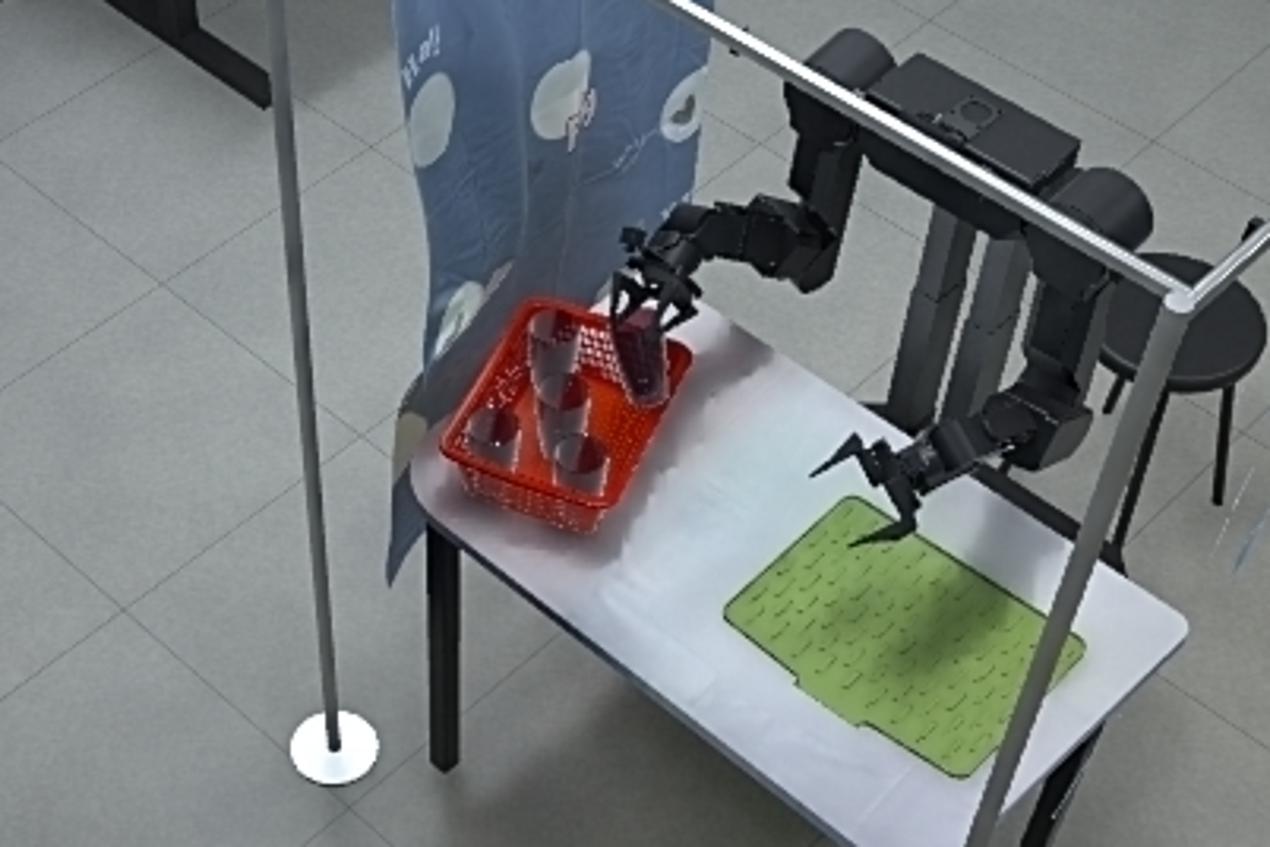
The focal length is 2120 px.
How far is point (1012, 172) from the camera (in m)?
2.670
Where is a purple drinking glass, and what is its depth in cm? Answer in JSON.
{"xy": [639, 358], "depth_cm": 291.4}
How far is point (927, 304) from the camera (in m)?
3.111
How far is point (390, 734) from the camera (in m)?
3.703
